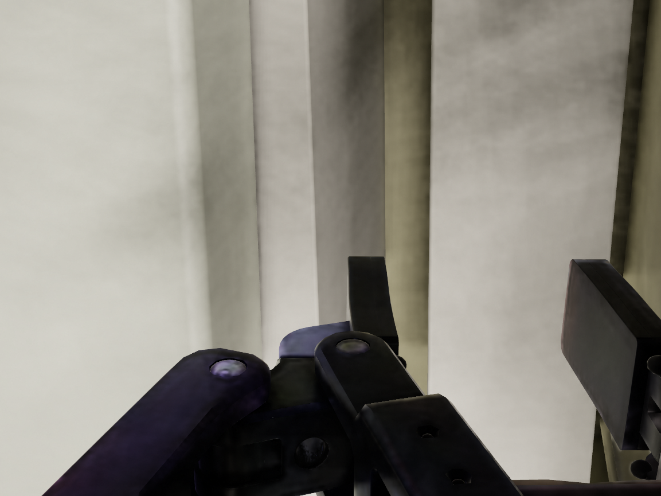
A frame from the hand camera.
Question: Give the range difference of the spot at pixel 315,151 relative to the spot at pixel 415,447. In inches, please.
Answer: Around 8.1 inches.

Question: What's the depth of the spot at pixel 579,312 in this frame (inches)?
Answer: Around 6.5 inches.

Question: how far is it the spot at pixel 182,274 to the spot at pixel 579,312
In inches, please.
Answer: Around 5.1 inches.

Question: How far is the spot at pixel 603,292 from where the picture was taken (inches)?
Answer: Around 6.0 inches.

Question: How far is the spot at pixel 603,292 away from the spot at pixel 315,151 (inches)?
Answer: Around 6.5 inches.

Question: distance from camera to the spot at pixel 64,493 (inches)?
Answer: Around 3.7 inches.

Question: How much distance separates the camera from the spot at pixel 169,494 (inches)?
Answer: Around 3.9 inches.

